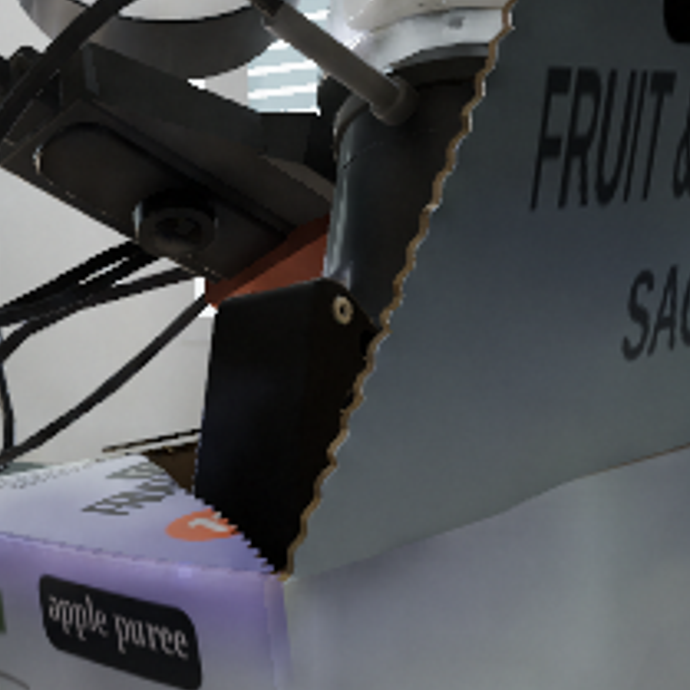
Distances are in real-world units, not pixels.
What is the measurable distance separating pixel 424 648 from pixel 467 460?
32 millimetres

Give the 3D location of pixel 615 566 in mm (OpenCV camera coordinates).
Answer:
(52, 43, 261)

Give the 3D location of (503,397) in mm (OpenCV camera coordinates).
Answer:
(27, 9, 230)

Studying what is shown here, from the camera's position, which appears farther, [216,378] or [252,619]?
[216,378]

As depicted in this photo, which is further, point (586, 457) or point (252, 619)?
point (586, 457)

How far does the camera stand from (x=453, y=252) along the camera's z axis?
210 mm

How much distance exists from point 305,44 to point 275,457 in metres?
0.09

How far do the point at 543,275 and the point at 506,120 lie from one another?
0.101 ft

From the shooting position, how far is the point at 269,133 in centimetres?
34.0

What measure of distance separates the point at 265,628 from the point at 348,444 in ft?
0.10

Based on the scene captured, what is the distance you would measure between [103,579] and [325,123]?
15.8cm

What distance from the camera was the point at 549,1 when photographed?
215 mm

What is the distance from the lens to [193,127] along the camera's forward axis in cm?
33.0

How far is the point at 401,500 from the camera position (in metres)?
0.21

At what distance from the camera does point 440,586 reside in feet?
0.73

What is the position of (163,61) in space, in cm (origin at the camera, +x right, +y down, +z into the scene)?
(-5.7, -8.9, 41.4)

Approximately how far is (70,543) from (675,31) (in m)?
0.14

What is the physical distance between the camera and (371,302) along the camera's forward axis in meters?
0.28

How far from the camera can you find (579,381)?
0.810 ft

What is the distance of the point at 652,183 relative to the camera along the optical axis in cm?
25.0
